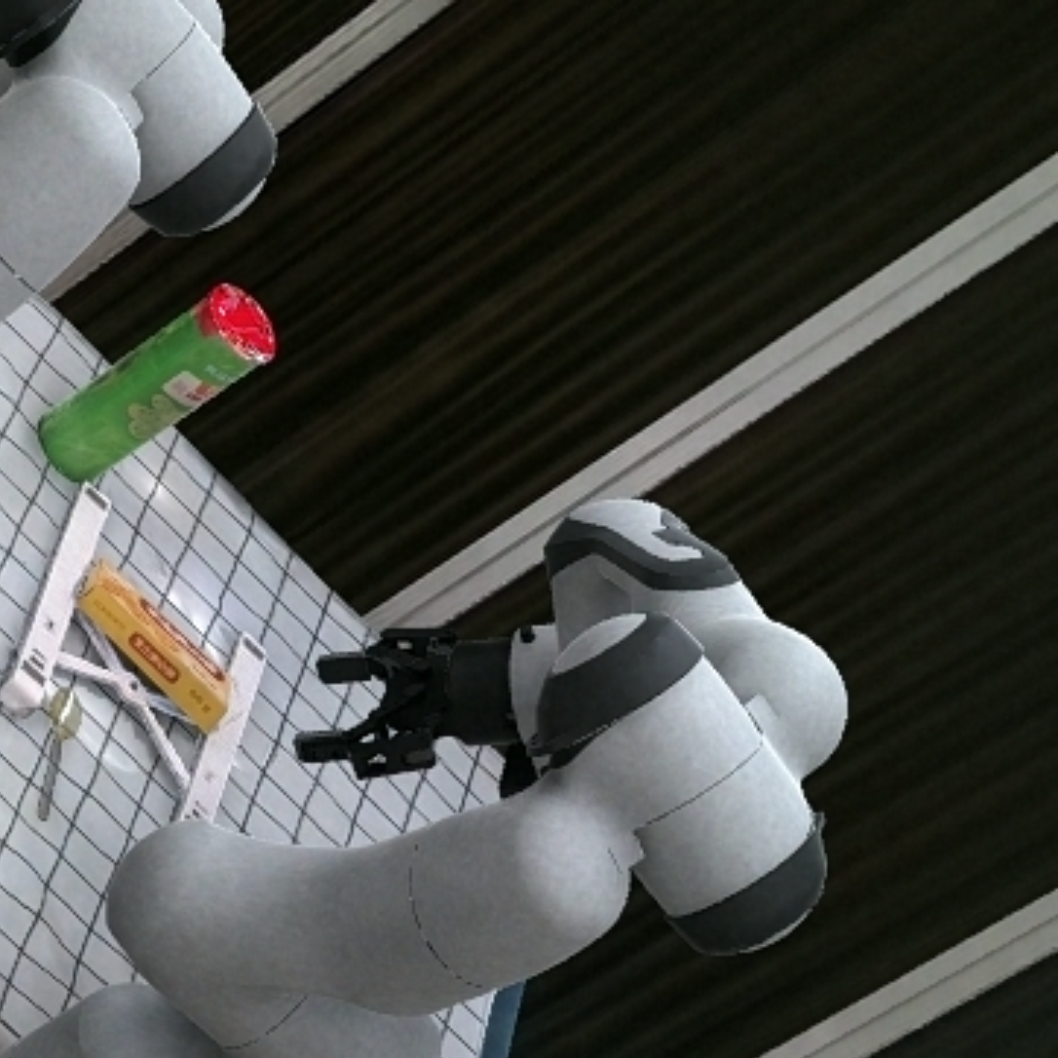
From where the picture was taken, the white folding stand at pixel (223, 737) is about 12.5 ft away.
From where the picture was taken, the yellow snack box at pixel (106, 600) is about 12.2 ft away.
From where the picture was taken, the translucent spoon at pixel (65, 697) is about 12.1 ft away.
